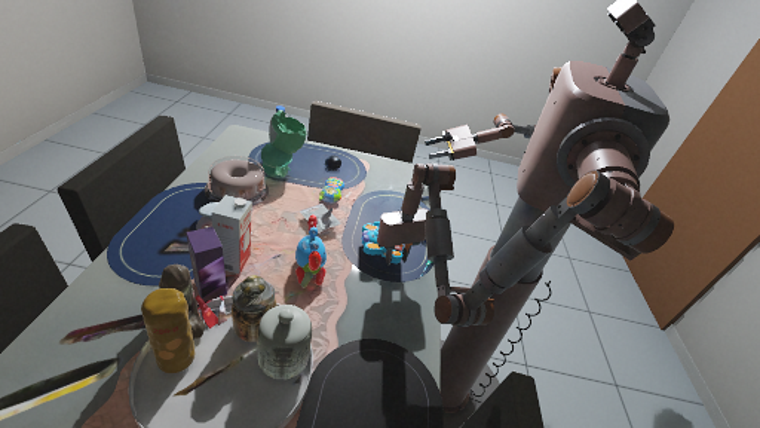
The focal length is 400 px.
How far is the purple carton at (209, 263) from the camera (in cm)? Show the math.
Real span ≈ 7.4 cm
Endpoints: (191, 266), (223, 261)
Span in the image = √((223 - 191)² + (266 - 261)²) = 32 px
Depth = focal length · real span / span in the image = 400 · 7.4 / 32 = 92.5 cm
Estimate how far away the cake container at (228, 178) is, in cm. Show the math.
Real span ≈ 16.7 cm
Endpoints: (207, 178), (263, 178)
Span in the image = 263 - 207 = 56 px
Depth = focal length · real span / span in the image = 400 · 16.7 / 56 = 119.3 cm
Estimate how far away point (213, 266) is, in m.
0.925
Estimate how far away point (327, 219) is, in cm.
125.4
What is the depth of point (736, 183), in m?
1.998
